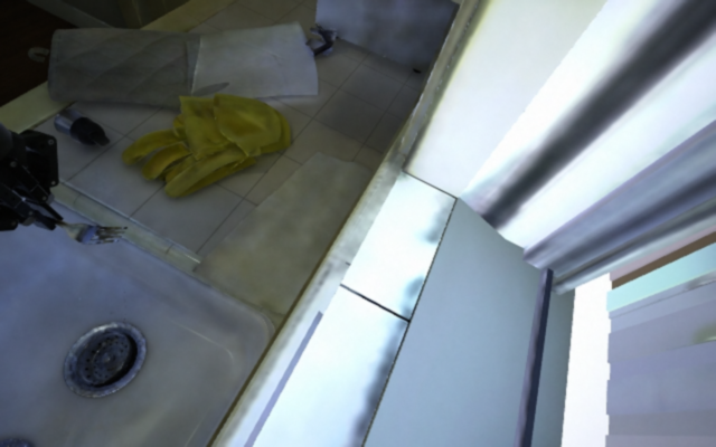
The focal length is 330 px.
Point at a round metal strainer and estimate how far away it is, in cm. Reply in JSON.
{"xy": [112, 362], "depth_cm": 54.2}
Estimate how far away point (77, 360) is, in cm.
52.7
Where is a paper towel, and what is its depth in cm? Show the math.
Pixel: (248, 73)
Edges: (195, 64), (314, 57)
Size in pixels = sqrt((314 - 195)^2 + (64 - 57)^2) = 119 px
Real size: about 24.0 cm
Depth = focal length * real size / size in pixels = 330 * 24.0 / 119 = 66.6 cm
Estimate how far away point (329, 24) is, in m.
0.730
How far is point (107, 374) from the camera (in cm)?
53.3
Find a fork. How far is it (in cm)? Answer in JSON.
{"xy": [96, 237], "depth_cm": 40.2}
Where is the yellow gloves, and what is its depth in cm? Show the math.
Pixel: (209, 134)
Edges: (145, 163), (269, 105)
Size in pixels = sqrt((269 - 145)^2 + (163 - 105)^2) = 137 px
Real size: about 21.9 cm
Depth = focal length * real size / size in pixels = 330 * 21.9 / 137 = 52.8 cm
